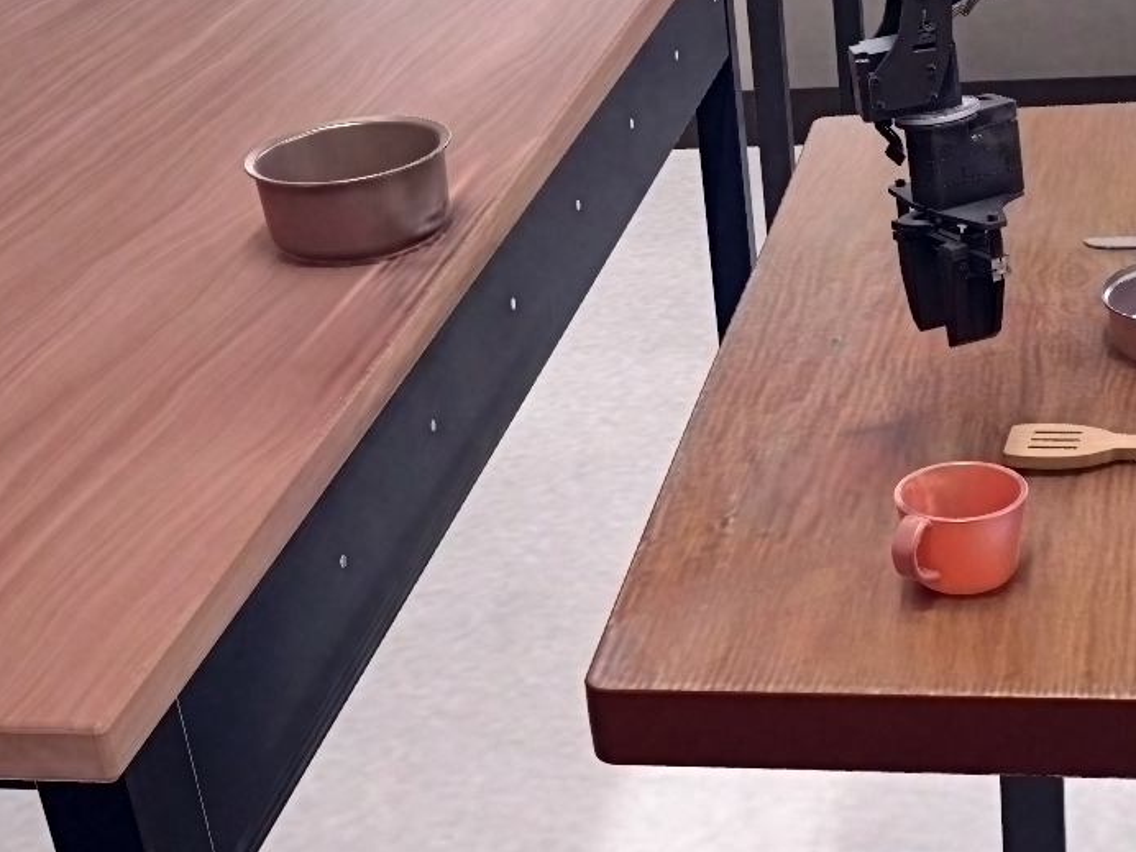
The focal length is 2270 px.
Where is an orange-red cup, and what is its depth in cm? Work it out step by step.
Position in the image: (936, 508)
Edges: (899, 523), (1020, 531)
Apparent size = sqrt((1020 - 899)^2 + (531 - 523)^2) = 121 px
Actual size ≈ 5.6 cm
Distance from the camera = focal length * actual size / apparent size = 2270 * 5.6 / 121 = 105.1 cm
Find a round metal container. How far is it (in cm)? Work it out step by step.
Position in the image: (386, 181)
Edges: (261, 205), (446, 174)
Apparent size = sqrt((446 - 261)^2 + (205 - 174)^2) = 188 px
Actual size ≈ 11.3 cm
Distance from the camera = focal length * actual size / apparent size = 2270 * 11.3 / 188 = 136.4 cm
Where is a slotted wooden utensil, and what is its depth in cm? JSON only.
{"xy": [1069, 440], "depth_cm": 112.6}
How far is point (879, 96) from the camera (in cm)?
102.3
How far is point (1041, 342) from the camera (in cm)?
125.6
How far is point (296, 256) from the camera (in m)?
1.372
